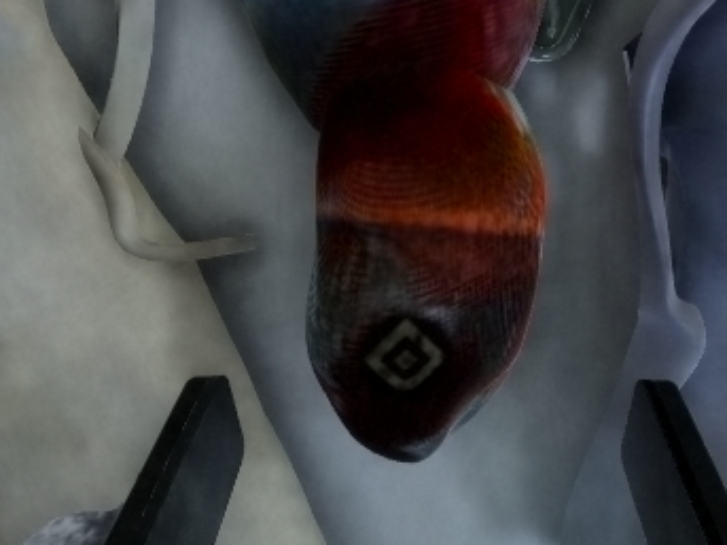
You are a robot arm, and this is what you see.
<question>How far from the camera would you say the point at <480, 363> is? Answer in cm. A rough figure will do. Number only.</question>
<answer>13</answer>
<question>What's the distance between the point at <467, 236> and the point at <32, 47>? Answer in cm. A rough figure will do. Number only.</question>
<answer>11</answer>
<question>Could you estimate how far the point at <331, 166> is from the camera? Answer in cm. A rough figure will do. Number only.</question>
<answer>14</answer>
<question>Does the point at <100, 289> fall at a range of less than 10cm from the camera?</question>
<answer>no</answer>
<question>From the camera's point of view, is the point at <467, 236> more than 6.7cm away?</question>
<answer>yes</answer>
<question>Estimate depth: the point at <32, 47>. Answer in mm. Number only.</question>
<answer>140</answer>
